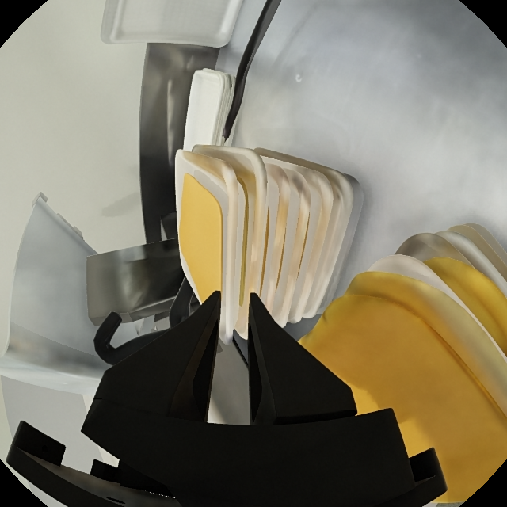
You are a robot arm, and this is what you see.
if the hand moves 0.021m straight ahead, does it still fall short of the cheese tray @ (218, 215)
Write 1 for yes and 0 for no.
1
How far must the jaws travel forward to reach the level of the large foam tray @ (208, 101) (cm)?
27.0cm forward.
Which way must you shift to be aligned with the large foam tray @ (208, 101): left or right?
Left.
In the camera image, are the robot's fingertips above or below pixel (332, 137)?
The robot's fingertips appear below pixel (332, 137) in the camera image.
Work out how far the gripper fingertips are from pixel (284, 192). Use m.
Pixel (284, 192) is 0.062m away.
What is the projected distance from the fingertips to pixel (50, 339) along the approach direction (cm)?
Roughly 0.5cm ahead of the tips.
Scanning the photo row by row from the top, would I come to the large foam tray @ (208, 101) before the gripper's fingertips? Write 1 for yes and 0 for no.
1.
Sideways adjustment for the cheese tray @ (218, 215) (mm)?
11mm to the left.
